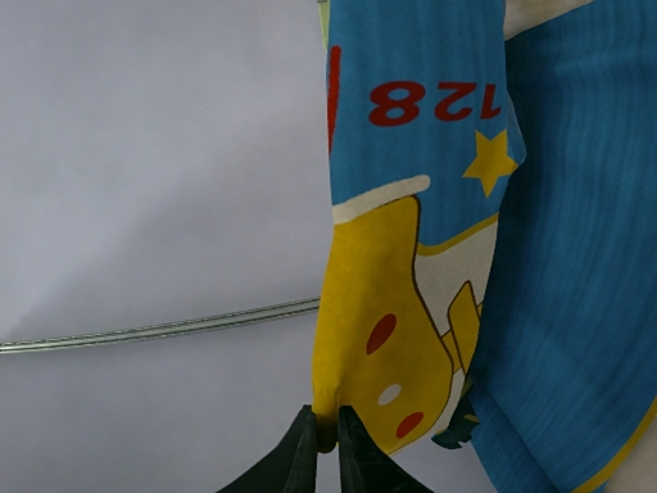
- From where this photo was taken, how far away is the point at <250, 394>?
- 38.1 centimeters
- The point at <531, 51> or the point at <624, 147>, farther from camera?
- the point at <531, 51>
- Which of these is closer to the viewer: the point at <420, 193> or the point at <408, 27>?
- the point at <408, 27>
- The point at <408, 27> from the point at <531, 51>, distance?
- 12.0 centimeters
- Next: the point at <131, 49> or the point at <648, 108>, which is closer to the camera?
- the point at <648, 108>
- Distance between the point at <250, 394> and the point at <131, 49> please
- 51.8 centimeters
